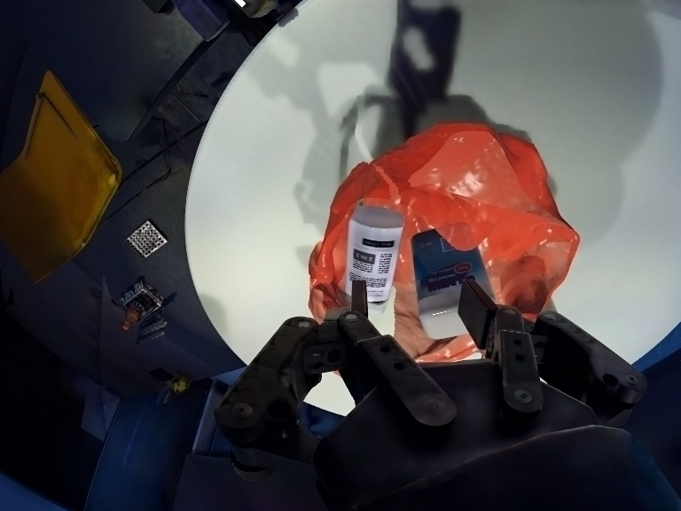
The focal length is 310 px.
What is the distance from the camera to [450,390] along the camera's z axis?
8.1cm

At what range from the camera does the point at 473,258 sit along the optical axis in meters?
0.227

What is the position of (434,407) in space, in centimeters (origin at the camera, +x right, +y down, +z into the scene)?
(2.3, 3.7, 6.8)

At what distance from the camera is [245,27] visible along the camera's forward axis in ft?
0.612

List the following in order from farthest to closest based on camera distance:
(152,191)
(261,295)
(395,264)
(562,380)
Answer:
(152,191)
(261,295)
(395,264)
(562,380)

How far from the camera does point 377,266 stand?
267 millimetres

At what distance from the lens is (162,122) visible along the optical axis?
49.10 inches

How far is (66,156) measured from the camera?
2.039 ft

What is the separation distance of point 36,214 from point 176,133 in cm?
79.6

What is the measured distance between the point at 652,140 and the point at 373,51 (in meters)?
0.279

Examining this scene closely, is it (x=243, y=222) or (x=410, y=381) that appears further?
(x=243, y=222)

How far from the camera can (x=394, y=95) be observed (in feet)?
0.666

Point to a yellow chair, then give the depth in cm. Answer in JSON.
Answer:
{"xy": [50, 224], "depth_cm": 69.6}

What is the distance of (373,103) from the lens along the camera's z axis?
209 mm

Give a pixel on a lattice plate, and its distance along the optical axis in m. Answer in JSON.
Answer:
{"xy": [145, 233], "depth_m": 1.683}

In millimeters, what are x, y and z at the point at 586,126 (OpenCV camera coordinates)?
(208, -109, 190)

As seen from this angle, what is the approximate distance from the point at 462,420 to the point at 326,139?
215 millimetres

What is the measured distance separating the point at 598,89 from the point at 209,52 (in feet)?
4.447

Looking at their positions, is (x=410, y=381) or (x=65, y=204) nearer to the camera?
(x=410, y=381)
